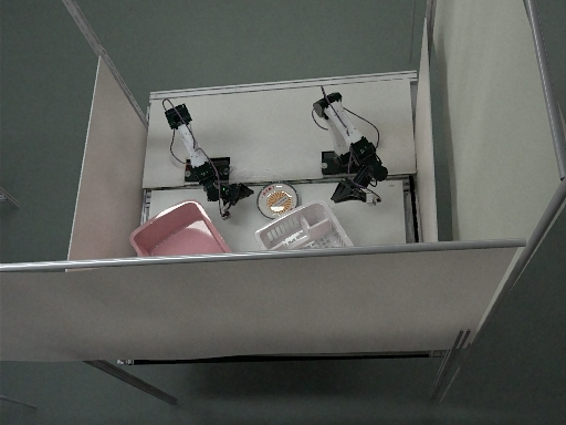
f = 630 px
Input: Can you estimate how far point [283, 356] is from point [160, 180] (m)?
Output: 1.0 meters.
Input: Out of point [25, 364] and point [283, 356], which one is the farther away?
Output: Point [25, 364].
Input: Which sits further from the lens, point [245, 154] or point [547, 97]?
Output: Point [245, 154].
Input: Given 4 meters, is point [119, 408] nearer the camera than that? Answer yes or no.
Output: Yes.
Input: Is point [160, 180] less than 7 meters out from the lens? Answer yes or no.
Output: Yes.
